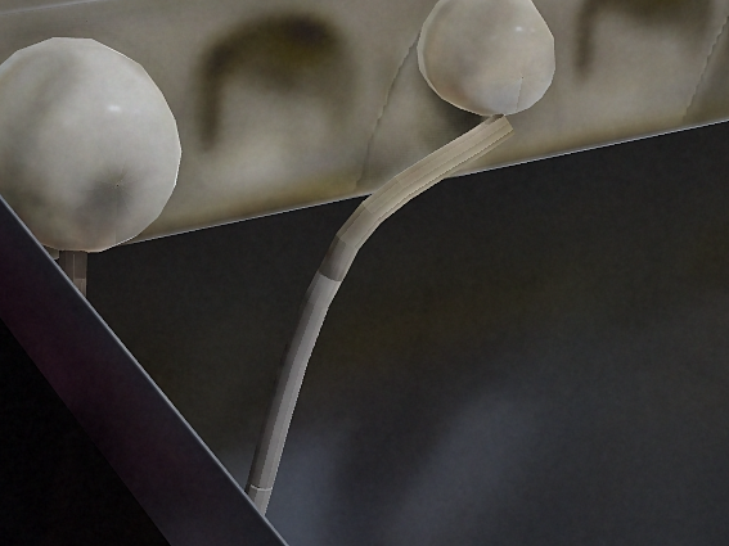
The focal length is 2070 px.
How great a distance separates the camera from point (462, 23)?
1.331 ft

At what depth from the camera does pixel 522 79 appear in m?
0.41

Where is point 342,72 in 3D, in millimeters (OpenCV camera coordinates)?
(-4, -40, 409)

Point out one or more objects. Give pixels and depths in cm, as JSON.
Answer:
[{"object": "power cord", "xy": [433, 165], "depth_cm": 41.0}, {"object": "power strip plug", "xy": [475, 25], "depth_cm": 40.4}]

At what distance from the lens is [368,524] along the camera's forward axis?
55.9 centimetres

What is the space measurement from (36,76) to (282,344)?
0.16m

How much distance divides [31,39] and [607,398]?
0.851 ft

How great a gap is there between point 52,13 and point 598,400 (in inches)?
10.07

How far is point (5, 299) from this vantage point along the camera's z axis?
0.22 m

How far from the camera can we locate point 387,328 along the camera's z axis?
52.8 centimetres

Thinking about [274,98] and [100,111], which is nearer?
[100,111]

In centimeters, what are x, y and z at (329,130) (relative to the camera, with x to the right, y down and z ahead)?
(-0.7, -2.9, 41.4)

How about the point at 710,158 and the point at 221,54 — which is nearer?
the point at 221,54

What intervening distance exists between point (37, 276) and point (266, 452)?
205 mm

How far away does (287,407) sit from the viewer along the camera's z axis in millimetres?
425

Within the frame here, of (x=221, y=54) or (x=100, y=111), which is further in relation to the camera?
(x=221, y=54)

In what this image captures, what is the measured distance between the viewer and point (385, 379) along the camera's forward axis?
1.759ft

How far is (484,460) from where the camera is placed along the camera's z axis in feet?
1.87
